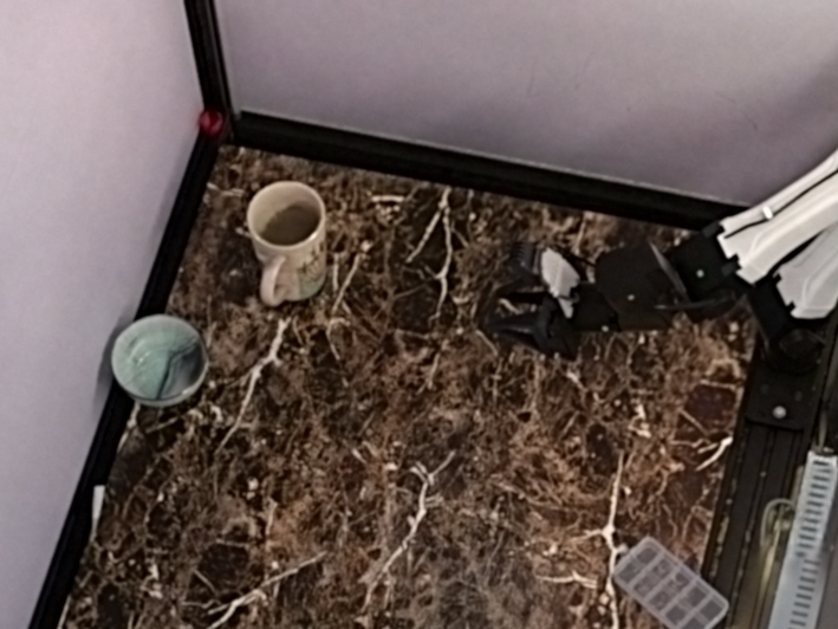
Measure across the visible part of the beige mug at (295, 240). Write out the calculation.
Physical span ≈ 8.5 cm
Opposite edges: (254, 248), (324, 235)
Span in pixels = √((324 - 254)² + (248 - 235)²) = 71 px
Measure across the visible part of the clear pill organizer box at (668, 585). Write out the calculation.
Physical span ≈ 6.8 cm
Opposite edges: (648, 609), (686, 565)
Span in pixels = √((686 - 648)² + (609 - 565)²) = 58 px
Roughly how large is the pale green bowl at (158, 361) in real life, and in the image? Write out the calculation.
Physical span ≈ 11.5 cm
Opposite edges: (111, 360), (208, 360)
Span in pixels = 208 - 111 = 97 px
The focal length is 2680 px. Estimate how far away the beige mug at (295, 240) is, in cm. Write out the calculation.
Distance from the camera = focal length · physical span / span in pixels = 2680 · 8.5 / 71 = 320.8 cm
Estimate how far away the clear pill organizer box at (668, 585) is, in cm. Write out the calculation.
Distance from the camera = focal length · physical span / span in pixels = 2680 · 6.8 / 58 = 314.2 cm
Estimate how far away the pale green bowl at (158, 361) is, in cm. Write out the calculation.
Distance from the camera = focal length · physical span / span in pixels = 2680 · 11.5 / 97 = 317.7 cm
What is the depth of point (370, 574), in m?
3.112
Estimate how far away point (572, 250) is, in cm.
326.1
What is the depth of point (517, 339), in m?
3.004
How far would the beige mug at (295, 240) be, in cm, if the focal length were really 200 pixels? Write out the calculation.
Distance from the camera = focal length · physical span / span in pixels = 200 · 8.5 / 71 = 23.9 cm
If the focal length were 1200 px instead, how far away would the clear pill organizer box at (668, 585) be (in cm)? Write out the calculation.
Distance from the camera = focal length · physical span / span in pixels = 1200 · 6.8 / 58 = 140.7 cm
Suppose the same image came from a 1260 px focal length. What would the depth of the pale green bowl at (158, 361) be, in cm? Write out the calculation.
Distance from the camera = focal length · physical span / span in pixels = 1260 · 11.5 / 97 = 149.4 cm
